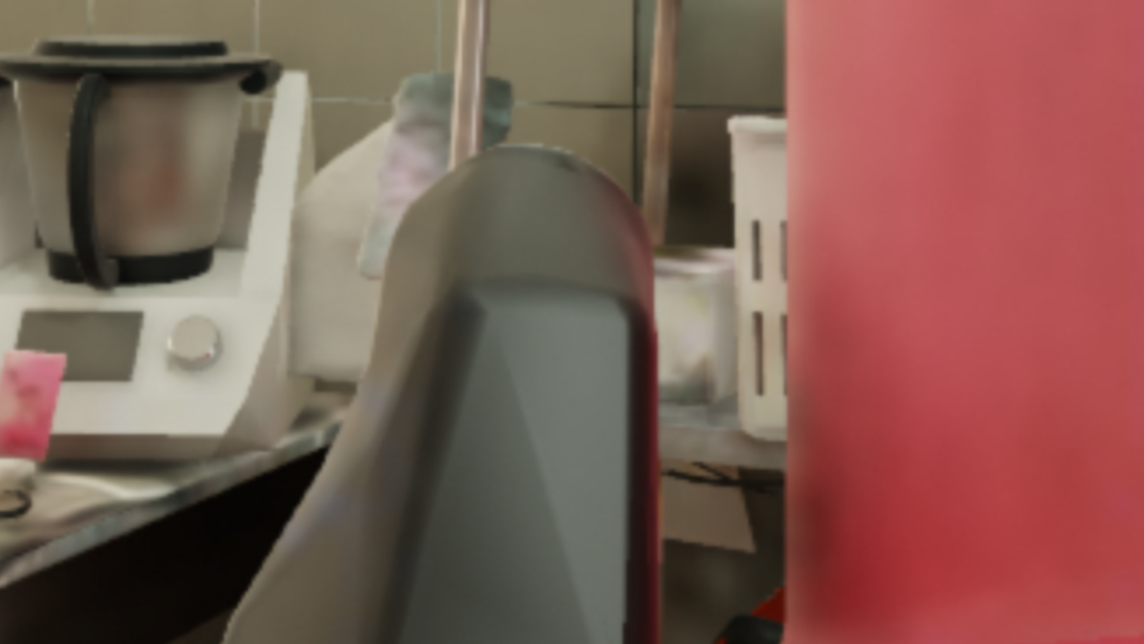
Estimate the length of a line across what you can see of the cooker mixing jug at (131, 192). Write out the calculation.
Actual span ≈ 21.3 cm
Edges: (131, 35), (131, 287)
Apparent span = 287 - 35 = 252 px
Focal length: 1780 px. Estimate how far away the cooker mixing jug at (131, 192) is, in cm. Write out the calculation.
Depth = focal length · actual span / apparent span = 1780 · 21.3 / 252 = 150.5 cm
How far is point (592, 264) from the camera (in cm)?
7.6
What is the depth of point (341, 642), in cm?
5.7
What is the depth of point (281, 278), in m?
1.491
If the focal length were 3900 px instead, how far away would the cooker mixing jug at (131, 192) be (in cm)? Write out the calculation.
Depth = focal length · actual span / apparent span = 3900 · 21.3 / 252 = 329.6 cm
